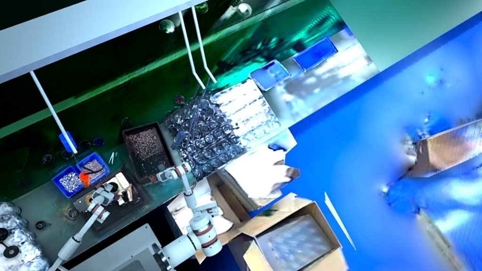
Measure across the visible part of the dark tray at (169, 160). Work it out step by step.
Actual size ≈ 22.8 cm
Edges: (129, 156), (167, 143)
Size in the image = √((167 - 129)² + (156 - 143)²) = 40 px
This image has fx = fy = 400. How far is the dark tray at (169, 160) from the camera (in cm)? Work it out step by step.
Depth = focal length · actual size / size in the image = 400 · 22.8 / 40 = 228.0 cm
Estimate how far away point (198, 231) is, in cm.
170.0
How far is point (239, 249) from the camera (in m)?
2.88
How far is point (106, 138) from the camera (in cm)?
234.4
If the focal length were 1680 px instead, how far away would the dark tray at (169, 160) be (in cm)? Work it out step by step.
Depth = focal length · actual size / size in the image = 1680 · 22.8 / 40 = 957.6 cm
